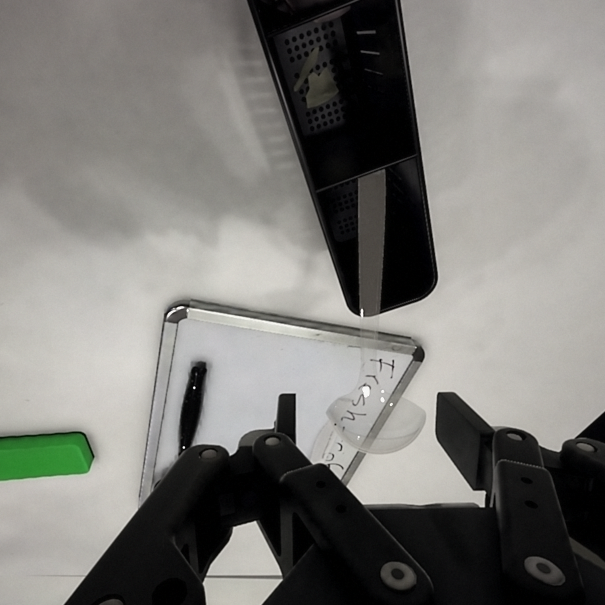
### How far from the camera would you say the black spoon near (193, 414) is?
41.3 cm

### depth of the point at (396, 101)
20.2 cm

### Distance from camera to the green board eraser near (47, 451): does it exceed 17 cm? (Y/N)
Y

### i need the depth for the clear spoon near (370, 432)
25.0 cm

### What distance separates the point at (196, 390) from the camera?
39.7 cm

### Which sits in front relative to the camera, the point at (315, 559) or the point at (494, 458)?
The point at (315, 559)

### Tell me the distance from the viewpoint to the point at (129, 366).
39.7 cm

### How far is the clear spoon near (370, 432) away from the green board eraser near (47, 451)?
37.9 cm

